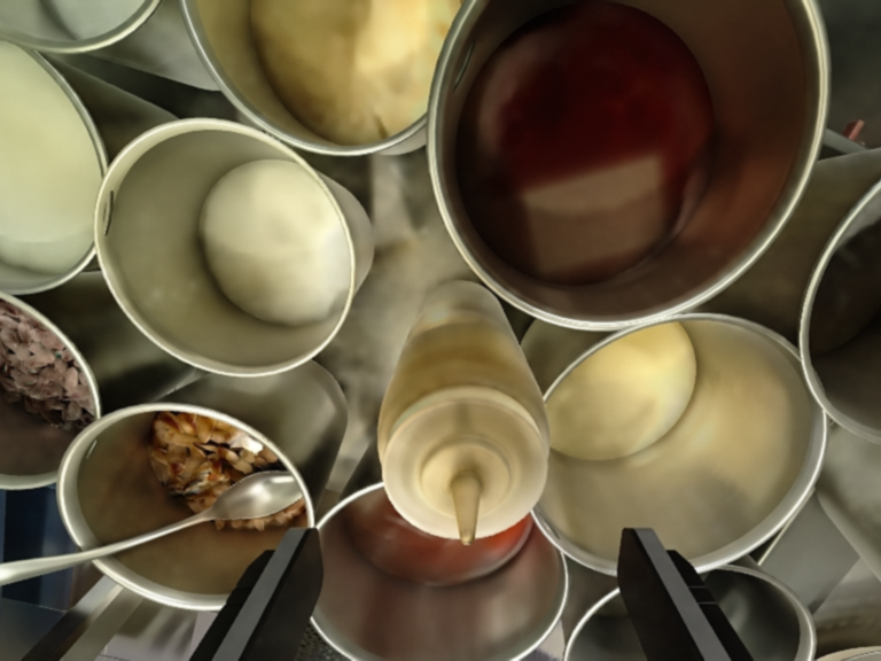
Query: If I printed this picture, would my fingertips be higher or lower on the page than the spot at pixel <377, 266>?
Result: In the picture, the fingertips appear lower than the spot at pixel <377, 266>.
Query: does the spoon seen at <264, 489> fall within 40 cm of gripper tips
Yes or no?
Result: yes
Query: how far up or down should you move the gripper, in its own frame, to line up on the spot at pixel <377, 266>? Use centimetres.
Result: The TCP, moving up or down in the end effector's frame to center on the spot at pixel <377, 266>, needs to go 5.4 cm up.
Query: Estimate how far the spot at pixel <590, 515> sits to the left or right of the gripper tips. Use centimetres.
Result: Roughly 8.1 cm right for the spot at pixel <590, 515>.
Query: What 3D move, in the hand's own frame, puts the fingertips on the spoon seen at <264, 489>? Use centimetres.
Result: The fingertips will meet the spoon seen at <264, 489> after a gripper-frame move of 13.9 cm left, 8.6 cm down and 13.1 cm forward.
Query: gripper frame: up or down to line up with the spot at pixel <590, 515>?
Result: To aim directly at the spot at pixel <590, 515>, the end effector must shift, in its own frame, down.
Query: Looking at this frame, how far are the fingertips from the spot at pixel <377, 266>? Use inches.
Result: roughly 9.3 in
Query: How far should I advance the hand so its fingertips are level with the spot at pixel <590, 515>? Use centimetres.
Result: The spot at pixel <590, 515> is 12.2 cm ahead.
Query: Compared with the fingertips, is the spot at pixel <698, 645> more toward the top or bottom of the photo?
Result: The spot at pixel <698, 645> is closer to the bottom edge than the fingertips.
